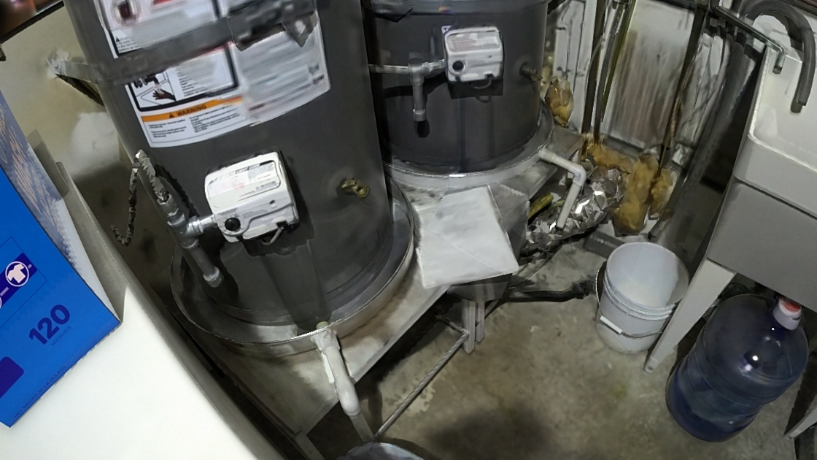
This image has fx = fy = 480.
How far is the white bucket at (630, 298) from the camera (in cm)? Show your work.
True span ≈ 33.2 cm
Edges: (604, 342), (663, 246)
Apparent span = sqrt((663 - 604)^2 + (342 - 246)^2) = 113 px
Depth = focal length * true span / apparent span = 480 * 33.2 / 113 = 141.0 cm
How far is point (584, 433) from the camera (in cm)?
121.9
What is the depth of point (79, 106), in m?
0.718
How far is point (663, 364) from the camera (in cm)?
135.1
